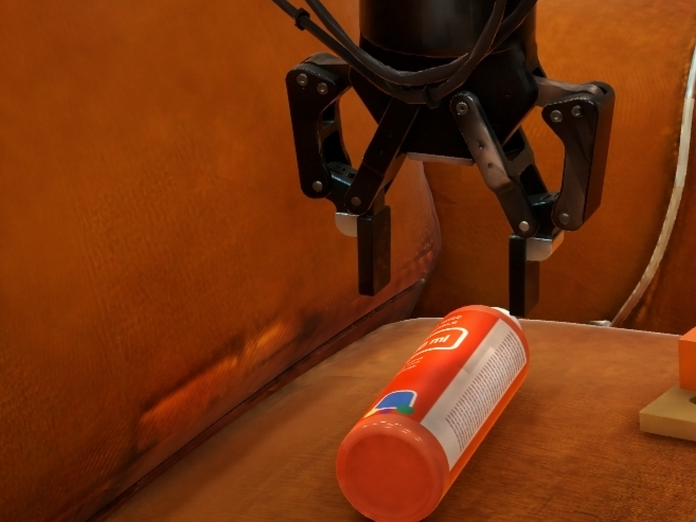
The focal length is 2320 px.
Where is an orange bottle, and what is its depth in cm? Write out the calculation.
Pixel: (464, 399)
Edges: (391, 381), (477, 446)
Size in the image = √((477 - 391)² + (446 - 381)²) = 108 px
Physical size ≈ 4.8 cm
Depth = focal length · physical size / size in the image = 2320 · 4.8 / 108 = 103.1 cm
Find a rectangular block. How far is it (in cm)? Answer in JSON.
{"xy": [664, 419], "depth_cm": 106.5}
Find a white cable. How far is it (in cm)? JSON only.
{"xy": [642, 282], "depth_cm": 121.2}
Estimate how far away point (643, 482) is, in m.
1.028
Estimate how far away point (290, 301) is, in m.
1.139
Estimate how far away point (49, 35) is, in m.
1.020
